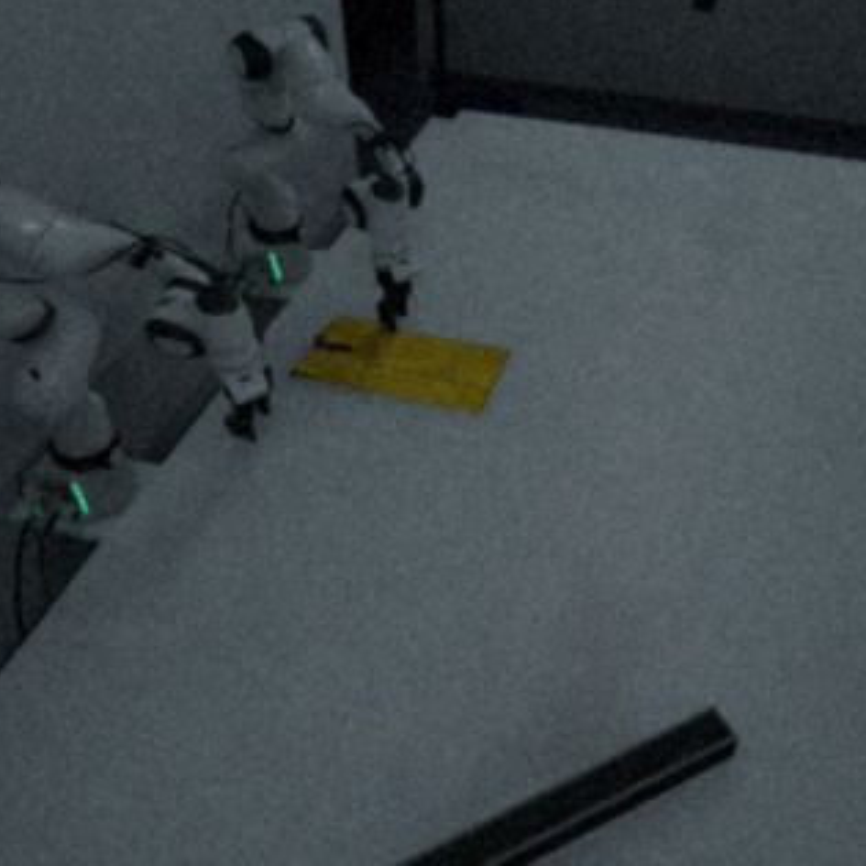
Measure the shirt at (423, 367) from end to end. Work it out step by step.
Physical size ≈ 40.8 cm
Opposite edges: (313, 345), (494, 381)
Size in the image = √((494 - 313)² + (381 - 345)²) = 185 px
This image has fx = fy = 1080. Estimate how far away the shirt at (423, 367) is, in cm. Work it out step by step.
Distance from the camera = focal length × physical size / size in the image = 1080 × 40.8 / 185 = 238.2 cm
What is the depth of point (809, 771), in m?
1.585
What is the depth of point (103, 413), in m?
2.059
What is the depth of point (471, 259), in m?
2.619
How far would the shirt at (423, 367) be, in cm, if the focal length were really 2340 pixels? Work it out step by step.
Distance from the camera = focal length × physical size / size in the image = 2340 × 40.8 / 185 = 516.1 cm
